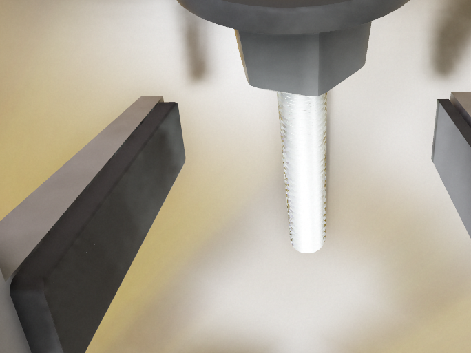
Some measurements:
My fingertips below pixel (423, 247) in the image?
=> No
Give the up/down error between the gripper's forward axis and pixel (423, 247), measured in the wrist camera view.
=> Down by 2.0 inches
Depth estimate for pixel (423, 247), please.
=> About 5.1 inches
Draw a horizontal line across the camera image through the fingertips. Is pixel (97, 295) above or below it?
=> Below
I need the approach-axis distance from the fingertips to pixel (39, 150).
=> About 0.9 inches
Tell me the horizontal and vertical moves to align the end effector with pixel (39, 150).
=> Left by 2.7 inches; down by 0.7 inches
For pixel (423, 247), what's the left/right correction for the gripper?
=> Right by 1.3 inches
